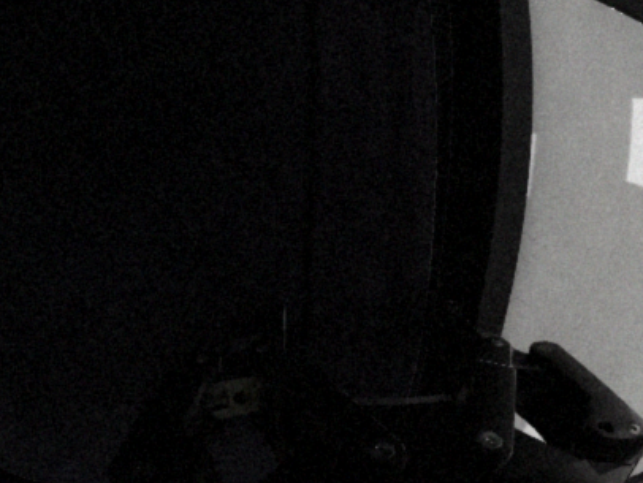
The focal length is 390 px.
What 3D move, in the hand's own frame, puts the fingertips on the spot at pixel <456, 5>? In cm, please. right: 5 centimetres, up: 15 centimetres, forward: 3 centimetres
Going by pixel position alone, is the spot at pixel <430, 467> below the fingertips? yes
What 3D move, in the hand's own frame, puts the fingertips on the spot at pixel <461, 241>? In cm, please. right: 5 centimetres, up: 3 centimetres, forward: 1 centimetre
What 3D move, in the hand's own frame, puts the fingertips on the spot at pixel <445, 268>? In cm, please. right: 5 centimetres, up: 2 centimetres, forward: 3 centimetres
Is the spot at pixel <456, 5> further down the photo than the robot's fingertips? no
